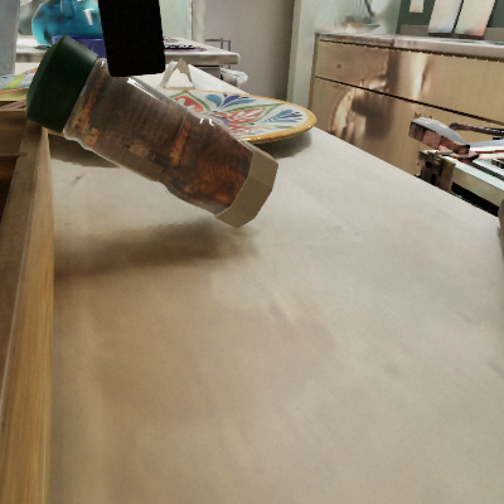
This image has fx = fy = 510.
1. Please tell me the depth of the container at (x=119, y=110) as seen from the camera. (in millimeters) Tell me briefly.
Around 220 millimetres.
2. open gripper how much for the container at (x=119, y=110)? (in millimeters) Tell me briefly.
Just about 39 millimetres.
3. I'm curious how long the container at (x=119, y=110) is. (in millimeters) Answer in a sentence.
I'd put the container at (x=119, y=110) at 96 millimetres.
